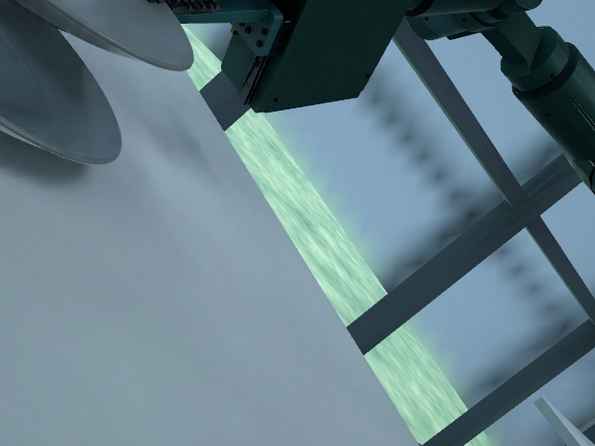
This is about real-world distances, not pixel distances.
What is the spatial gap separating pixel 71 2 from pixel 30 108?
55 mm

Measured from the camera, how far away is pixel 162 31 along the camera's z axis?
0.342 metres

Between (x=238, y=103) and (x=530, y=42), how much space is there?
1.332 m

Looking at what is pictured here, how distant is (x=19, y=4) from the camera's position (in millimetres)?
262

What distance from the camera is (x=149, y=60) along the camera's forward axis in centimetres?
26.7

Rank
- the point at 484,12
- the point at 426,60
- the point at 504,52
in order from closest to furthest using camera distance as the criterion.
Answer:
the point at 484,12 < the point at 504,52 < the point at 426,60

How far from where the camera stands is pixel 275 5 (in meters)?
0.422

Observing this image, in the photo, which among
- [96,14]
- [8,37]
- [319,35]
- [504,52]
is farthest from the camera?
[504,52]

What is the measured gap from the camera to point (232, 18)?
399mm

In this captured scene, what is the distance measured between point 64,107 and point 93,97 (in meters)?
0.023

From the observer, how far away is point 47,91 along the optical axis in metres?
0.358

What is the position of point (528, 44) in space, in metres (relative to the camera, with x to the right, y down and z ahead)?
(0.181, -0.139, 0.608)

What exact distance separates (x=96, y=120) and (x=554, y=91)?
0.393 m

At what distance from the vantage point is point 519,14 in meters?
0.602

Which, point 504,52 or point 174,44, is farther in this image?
point 504,52

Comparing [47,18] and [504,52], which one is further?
[504,52]

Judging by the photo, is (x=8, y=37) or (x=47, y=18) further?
(x=8, y=37)

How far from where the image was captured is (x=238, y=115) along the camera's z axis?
75.37 inches

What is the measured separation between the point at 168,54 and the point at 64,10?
3.37 inches

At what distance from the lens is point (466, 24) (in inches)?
22.69

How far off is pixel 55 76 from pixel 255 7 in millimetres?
109

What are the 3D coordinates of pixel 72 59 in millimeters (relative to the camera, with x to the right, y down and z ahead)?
(-114, -83, 391)

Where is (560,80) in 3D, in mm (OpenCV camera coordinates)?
(209, -114, 618)
